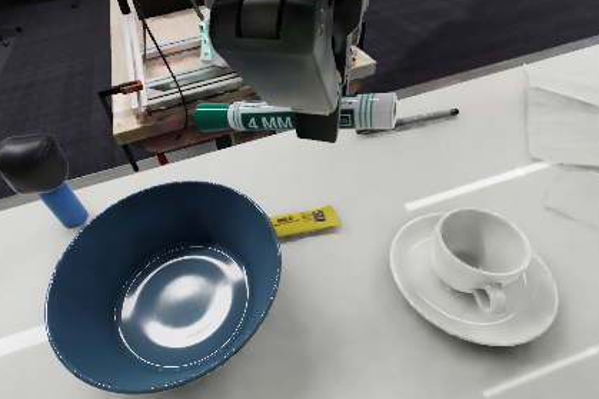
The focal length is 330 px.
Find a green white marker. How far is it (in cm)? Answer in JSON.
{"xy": [352, 116], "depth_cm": 16.4}
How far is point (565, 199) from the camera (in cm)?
33.1
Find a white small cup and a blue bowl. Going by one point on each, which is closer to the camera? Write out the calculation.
White small cup: at (463, 233), depth ≈ 28.3 cm
Blue bowl: at (215, 273), depth ≈ 31.2 cm
Depths: 28.3 < 31.2
Closer: white small cup
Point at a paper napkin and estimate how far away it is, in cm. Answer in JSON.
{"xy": [551, 122], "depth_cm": 40.7}
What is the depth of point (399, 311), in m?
0.276
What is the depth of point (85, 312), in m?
0.265
